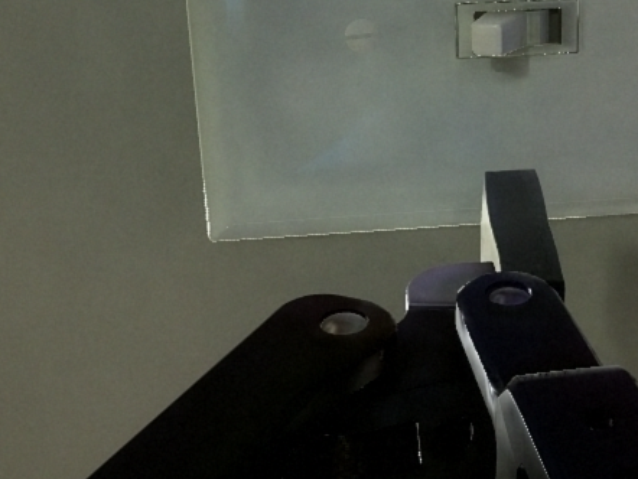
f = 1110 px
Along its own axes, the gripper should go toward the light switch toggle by 18 millimetres left and 20 millimetres up.
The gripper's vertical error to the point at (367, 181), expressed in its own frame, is 13 millimetres down.
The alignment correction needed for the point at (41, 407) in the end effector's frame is 112 millimetres left and 61 millimetres down.
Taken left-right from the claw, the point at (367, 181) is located 43 millimetres left.
